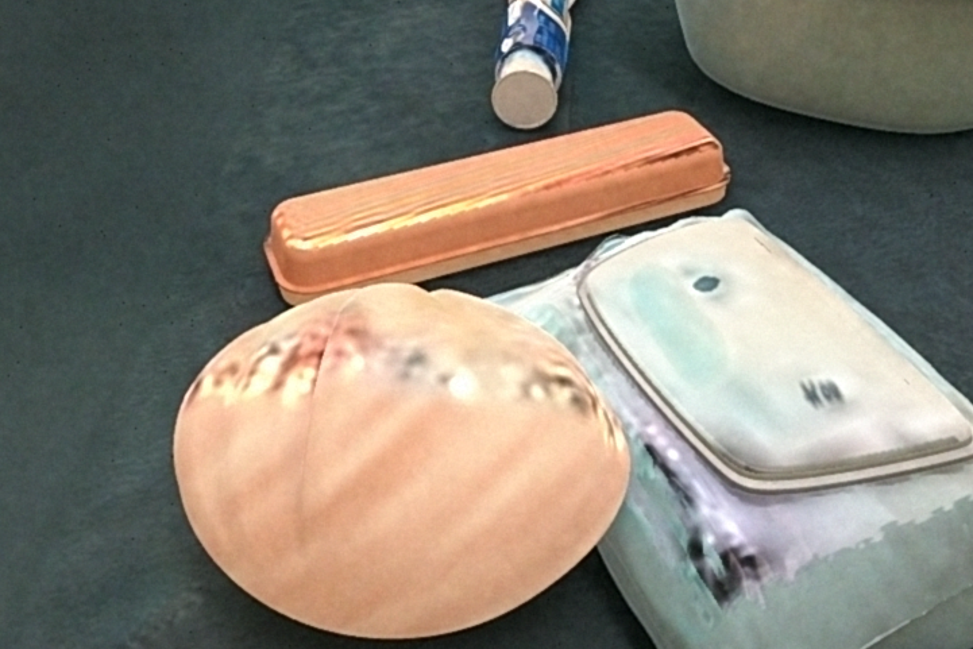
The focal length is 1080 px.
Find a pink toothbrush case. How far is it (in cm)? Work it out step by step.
Position in the image: (591, 180)
Opposite edges: (266, 256), (719, 143)
Size in the image = sqrt((719 - 266)^2 + (256 - 143)^2) = 467 px
Actual size ≈ 19.6 cm
Depth = focal length * actual size / size in the image = 1080 * 19.6 / 467 = 45.3 cm
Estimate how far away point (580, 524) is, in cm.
27.4
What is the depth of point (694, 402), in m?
0.298
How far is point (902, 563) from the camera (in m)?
0.273
